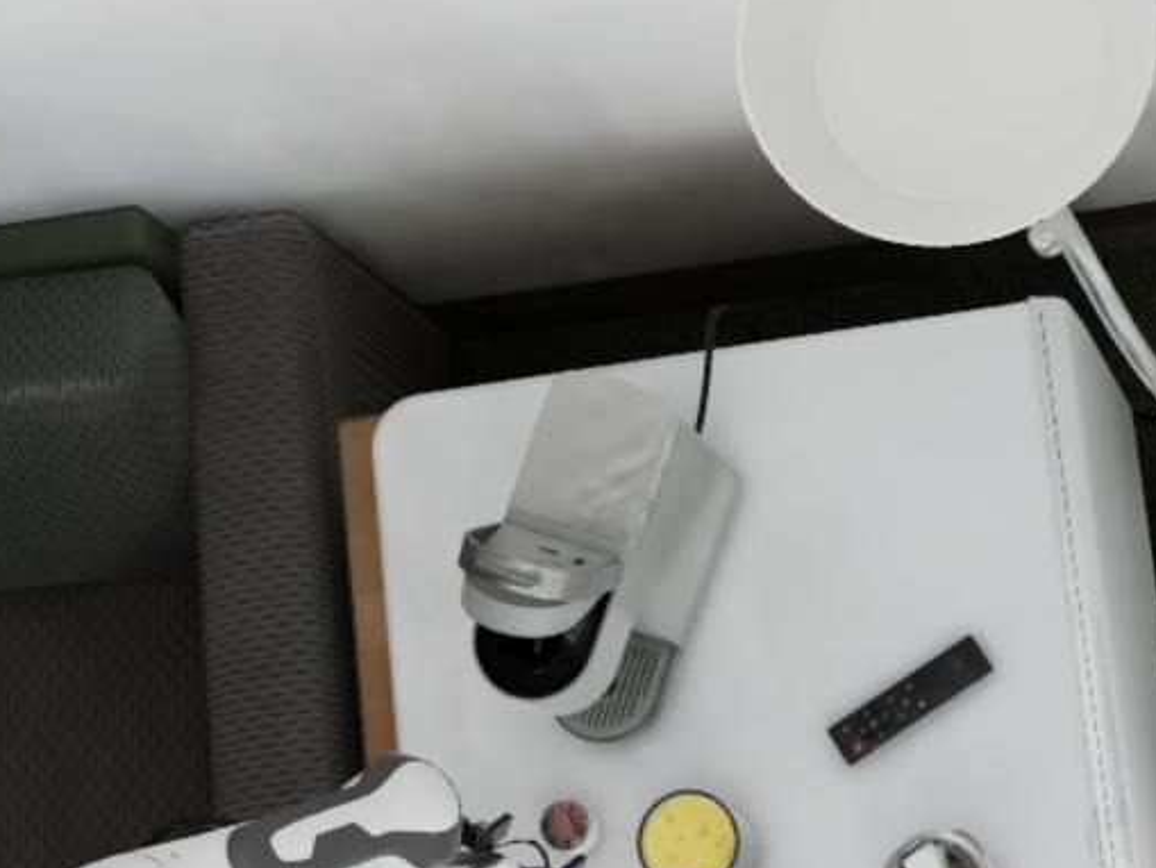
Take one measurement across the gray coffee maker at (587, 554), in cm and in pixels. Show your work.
Real size ≈ 28.3 cm
Opposite edges: (531, 711), (646, 390)
Size in pixels = sqrt((646 - 531)^2 + (711 - 390)^2) = 341 px
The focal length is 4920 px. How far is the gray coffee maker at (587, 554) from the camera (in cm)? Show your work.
Distance = focal length * real size / size in pixels = 4920 * 28.3 / 341 = 408.3 cm
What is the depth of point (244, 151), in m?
4.49
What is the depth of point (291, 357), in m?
4.58
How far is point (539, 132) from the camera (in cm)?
451.1
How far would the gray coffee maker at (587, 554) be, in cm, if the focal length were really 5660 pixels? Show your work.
Distance = focal length * real size / size in pixels = 5660 * 28.3 / 341 = 469.7 cm
